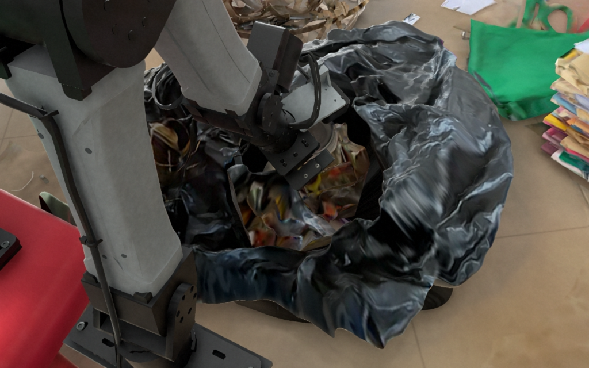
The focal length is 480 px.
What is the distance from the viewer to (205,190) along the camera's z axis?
30.84 inches

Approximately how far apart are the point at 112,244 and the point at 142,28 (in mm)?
161

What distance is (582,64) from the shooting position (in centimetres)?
85.1

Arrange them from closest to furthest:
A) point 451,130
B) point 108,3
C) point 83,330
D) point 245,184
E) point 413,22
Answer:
1. point 108,3
2. point 83,330
3. point 451,130
4. point 245,184
5. point 413,22

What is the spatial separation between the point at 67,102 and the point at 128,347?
0.26m

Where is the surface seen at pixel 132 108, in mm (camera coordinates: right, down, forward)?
(-96, -45, 284)

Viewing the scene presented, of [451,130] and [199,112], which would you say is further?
[451,130]

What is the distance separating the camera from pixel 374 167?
0.96 meters

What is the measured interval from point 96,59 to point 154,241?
16.9 cm

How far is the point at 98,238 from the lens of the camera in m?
0.33

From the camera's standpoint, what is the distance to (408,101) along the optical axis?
30.10 inches

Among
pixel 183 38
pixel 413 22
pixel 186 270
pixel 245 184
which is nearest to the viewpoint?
pixel 183 38

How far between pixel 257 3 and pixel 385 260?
64.7cm

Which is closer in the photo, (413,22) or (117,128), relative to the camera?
(117,128)

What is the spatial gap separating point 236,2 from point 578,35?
2.893 feet

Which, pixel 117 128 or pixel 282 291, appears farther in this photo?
pixel 282 291

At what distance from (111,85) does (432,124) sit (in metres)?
0.54

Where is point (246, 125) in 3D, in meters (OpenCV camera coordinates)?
(-0.045, -0.055, 0.445)

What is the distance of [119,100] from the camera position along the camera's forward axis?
26.6 cm

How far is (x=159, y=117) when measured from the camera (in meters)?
0.82

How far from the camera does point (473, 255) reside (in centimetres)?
68.4

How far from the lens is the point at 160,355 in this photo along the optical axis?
0.42 m

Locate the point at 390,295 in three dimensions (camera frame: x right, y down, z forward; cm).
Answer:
(13.3, 15.4, 66.2)
